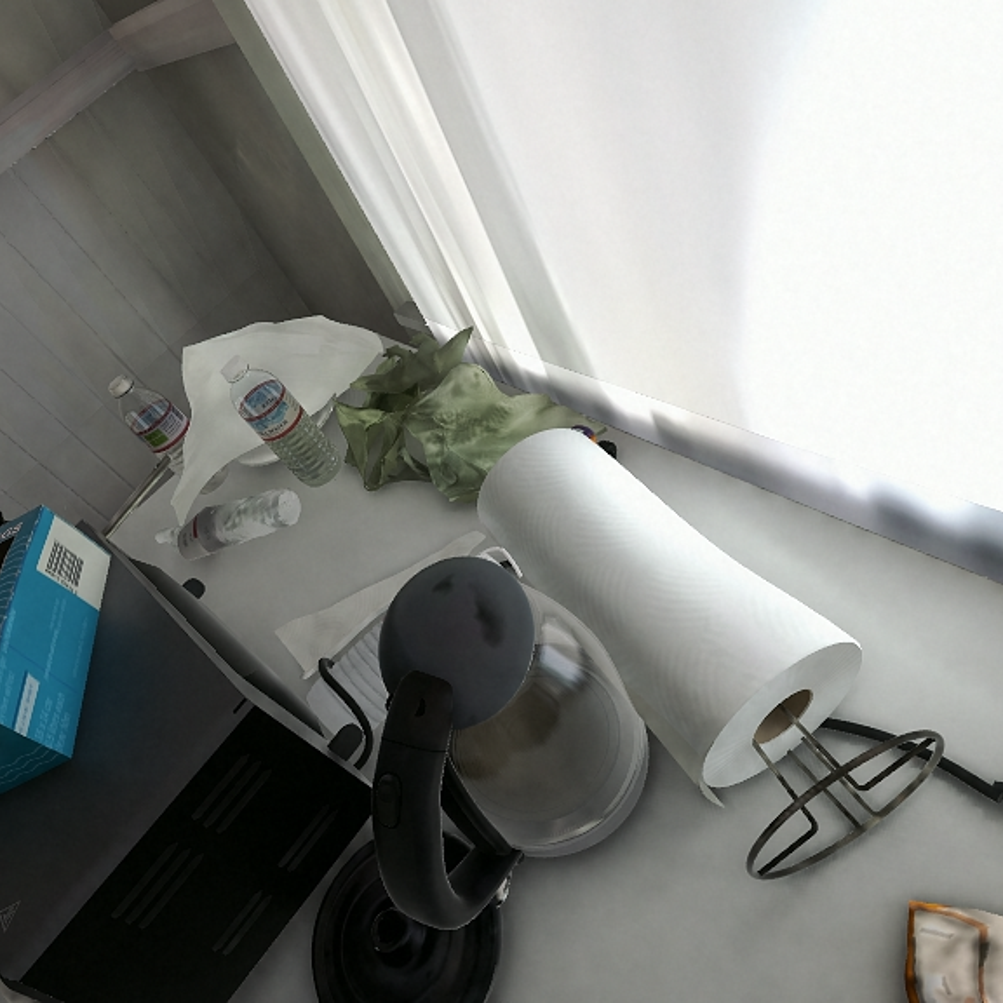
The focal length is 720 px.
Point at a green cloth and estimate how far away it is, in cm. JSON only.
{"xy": [462, 462], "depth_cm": 76.8}
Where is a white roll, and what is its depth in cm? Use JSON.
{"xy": [674, 662], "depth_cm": 43.3}
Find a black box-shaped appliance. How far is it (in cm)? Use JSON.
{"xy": [237, 796], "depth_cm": 46.8}
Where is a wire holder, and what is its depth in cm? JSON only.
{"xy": [930, 763], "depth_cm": 40.0}
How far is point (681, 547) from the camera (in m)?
0.49
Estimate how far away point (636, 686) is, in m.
0.46
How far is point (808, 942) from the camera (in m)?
0.41
